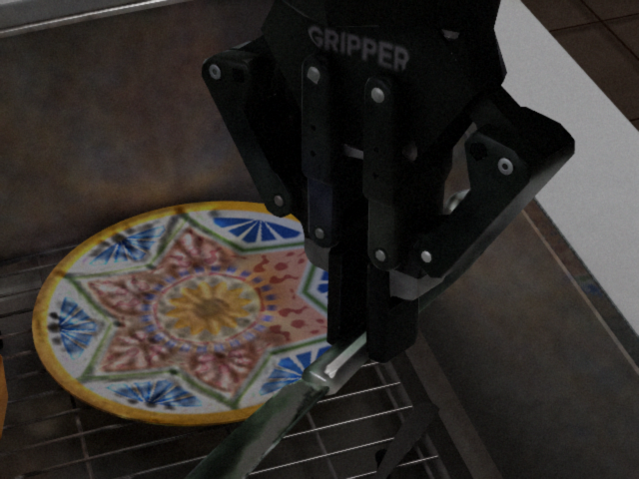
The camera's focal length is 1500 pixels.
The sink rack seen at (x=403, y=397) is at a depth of 107 centimetres.
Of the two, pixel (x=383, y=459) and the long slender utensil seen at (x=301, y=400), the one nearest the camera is the long slender utensil seen at (x=301, y=400).
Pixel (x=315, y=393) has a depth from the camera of 49 centimetres.
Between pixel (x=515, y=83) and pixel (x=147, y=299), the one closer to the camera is pixel (x=515, y=83).
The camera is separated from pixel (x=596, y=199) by 88 centimetres.
